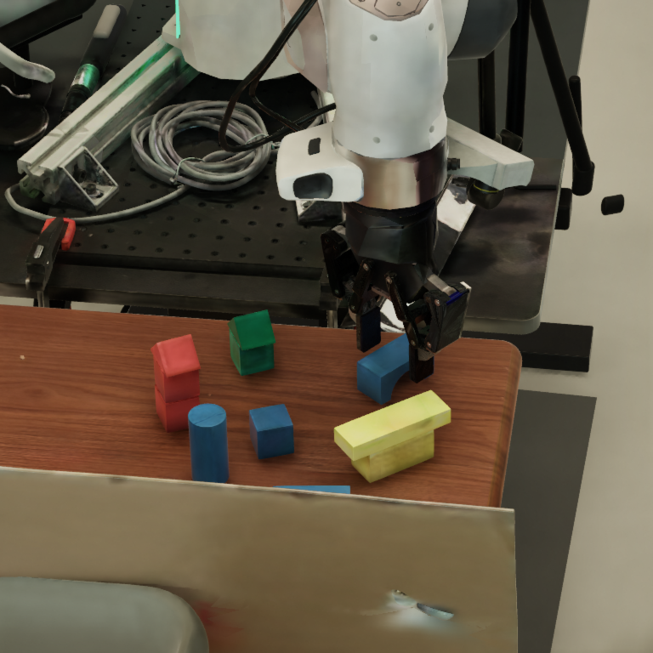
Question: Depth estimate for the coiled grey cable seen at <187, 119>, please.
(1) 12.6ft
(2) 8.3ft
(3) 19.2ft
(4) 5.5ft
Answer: (2) 8.3ft

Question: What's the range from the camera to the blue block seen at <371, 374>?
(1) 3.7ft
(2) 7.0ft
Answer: (2) 7.0ft

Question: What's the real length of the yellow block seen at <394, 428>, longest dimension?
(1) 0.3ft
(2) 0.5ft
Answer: (1) 0.3ft

